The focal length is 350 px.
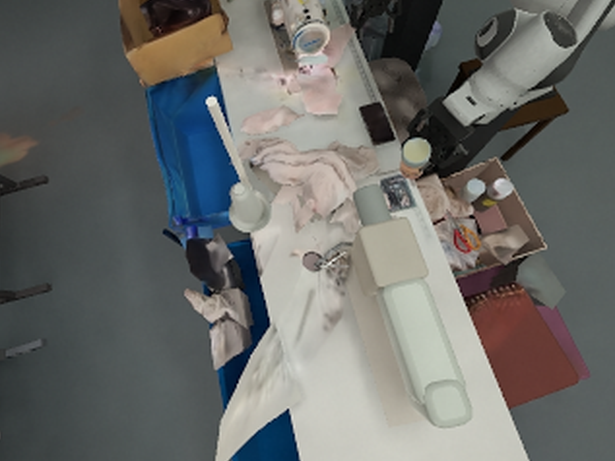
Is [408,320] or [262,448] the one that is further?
[262,448]

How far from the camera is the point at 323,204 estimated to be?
3.453 feet

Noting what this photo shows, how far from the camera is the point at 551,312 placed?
1.587 meters

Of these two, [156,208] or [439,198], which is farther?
[156,208]

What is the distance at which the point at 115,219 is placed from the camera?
6.303 feet

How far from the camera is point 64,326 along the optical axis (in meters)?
1.759

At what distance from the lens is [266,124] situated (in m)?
1.192

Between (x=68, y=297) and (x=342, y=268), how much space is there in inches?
64.14

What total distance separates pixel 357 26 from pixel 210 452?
1.829 meters

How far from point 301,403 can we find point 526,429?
1.206 m

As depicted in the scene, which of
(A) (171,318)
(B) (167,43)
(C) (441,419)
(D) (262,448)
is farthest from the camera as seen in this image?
(A) (171,318)

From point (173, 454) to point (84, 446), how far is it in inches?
17.86

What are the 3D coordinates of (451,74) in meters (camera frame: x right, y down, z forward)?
(0.819, -0.924, 2.150)

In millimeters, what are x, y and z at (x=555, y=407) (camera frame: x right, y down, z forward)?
(1024, 743, 1684)

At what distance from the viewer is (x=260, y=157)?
1073 mm

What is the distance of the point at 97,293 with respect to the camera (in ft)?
5.927

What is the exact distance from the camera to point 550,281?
4.567 ft
